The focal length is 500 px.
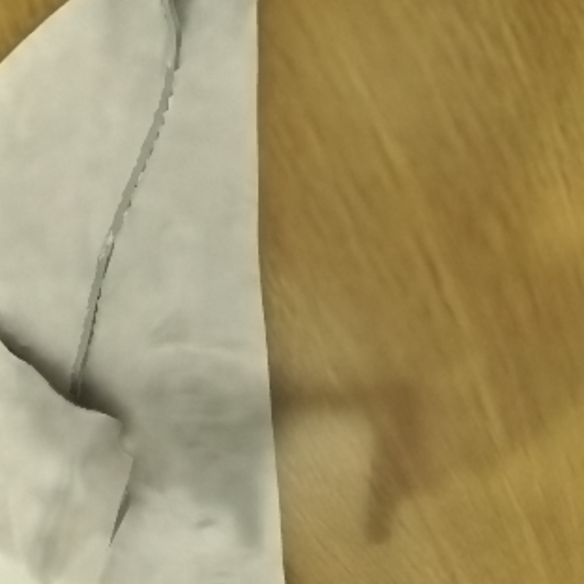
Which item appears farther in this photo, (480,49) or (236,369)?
(236,369)

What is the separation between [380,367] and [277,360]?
2.4cm

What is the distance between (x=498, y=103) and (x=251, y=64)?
0.177 ft

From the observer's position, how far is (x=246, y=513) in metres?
0.130

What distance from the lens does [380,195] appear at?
105mm

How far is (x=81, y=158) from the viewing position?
0.105 m

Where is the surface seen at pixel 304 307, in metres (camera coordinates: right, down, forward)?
(0.003, 0.004, 0.113)

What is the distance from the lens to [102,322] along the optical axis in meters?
0.115

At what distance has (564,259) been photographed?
4.16 inches

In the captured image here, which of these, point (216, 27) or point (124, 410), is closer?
point (216, 27)

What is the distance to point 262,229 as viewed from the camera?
109 millimetres

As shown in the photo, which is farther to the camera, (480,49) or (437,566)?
(437,566)

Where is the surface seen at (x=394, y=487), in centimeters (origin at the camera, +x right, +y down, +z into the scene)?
(2.6, 5.2, 12.5)

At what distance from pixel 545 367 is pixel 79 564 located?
0.130 m

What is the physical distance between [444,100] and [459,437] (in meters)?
0.082

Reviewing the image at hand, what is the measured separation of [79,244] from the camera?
0.363 feet

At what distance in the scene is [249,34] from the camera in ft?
0.316
